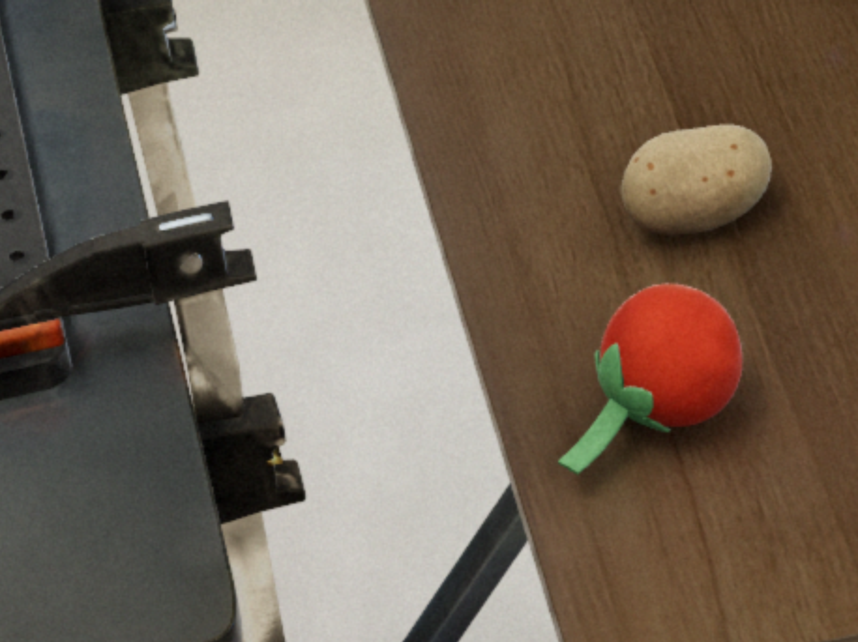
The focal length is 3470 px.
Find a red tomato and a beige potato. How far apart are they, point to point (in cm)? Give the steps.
Red tomato: pixel (680, 373), depth: about 123.9 cm
Beige potato: pixel (673, 193), depth: about 133.8 cm
Offset across the image: about 6.8 cm
Depth offset = 133.8 - 123.9 = 9.9 cm
Distance = sqrt(offset across the image^2 + depth offset^2) = sqrt(6.8^2 + 9.9^2) = 12.0 cm
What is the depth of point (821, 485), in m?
1.242
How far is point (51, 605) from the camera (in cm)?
115.3
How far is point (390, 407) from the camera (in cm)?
235.9
